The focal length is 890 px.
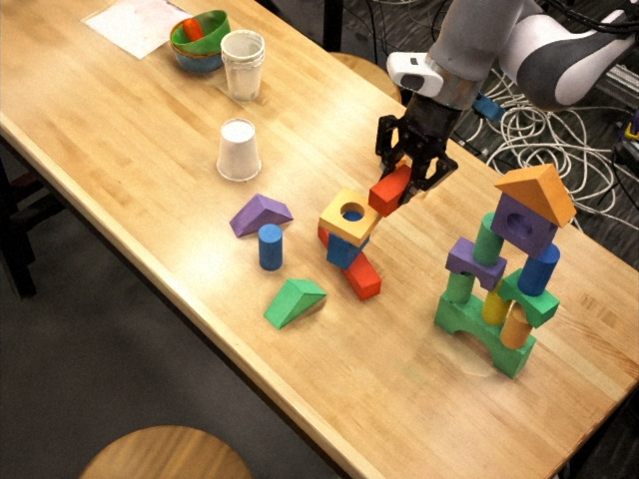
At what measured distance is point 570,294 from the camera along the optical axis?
1.46 metres

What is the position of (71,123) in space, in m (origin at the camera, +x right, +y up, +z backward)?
(-0.459, 0.215, -1.646)

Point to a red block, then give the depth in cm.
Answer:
(383, 191), 130.8 cm

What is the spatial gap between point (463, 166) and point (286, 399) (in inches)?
22.58

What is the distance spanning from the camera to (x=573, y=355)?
1.39 metres

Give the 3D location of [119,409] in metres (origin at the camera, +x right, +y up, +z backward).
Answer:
(-0.527, -0.448, -2.344)

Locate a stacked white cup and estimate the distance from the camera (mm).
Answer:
[251, 44], 1668 mm

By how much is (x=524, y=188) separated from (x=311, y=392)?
45.4 centimetres

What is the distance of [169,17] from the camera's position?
1843 millimetres

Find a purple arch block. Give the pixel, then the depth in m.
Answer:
(489,280), 1.250 m

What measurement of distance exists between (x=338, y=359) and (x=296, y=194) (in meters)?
0.34

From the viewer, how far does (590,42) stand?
1134mm

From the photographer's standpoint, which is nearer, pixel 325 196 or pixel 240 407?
pixel 325 196

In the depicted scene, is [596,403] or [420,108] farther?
[596,403]

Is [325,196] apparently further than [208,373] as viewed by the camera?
No

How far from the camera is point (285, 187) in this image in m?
1.57

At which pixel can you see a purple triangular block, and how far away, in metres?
[273, 210], 1.487 metres

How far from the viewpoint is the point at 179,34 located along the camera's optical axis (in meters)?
1.75

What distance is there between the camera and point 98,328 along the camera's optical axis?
249.3 centimetres

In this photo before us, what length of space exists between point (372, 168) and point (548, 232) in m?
0.54

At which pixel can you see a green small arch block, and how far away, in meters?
(546, 310), 1.205 meters

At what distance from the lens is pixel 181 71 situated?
1747 mm
